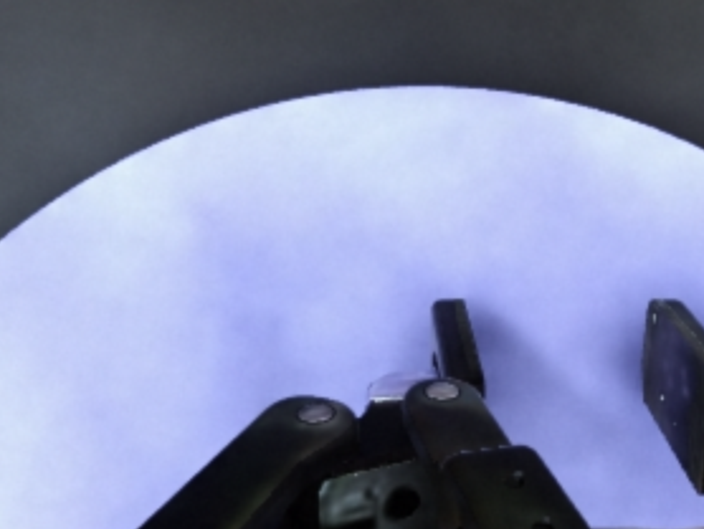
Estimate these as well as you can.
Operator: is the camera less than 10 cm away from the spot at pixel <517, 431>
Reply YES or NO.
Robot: NO.
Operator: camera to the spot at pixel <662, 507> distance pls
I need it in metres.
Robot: Approximately 0.170 m.
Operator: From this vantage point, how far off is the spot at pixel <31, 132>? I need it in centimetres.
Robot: Maybe 19.3 cm.
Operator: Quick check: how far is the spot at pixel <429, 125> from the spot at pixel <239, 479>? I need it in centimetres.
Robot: Looks like 9.7 cm.
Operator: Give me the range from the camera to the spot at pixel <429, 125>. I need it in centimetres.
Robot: Approximately 18.3 cm.
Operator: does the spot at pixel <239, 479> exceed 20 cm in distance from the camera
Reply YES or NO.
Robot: NO.
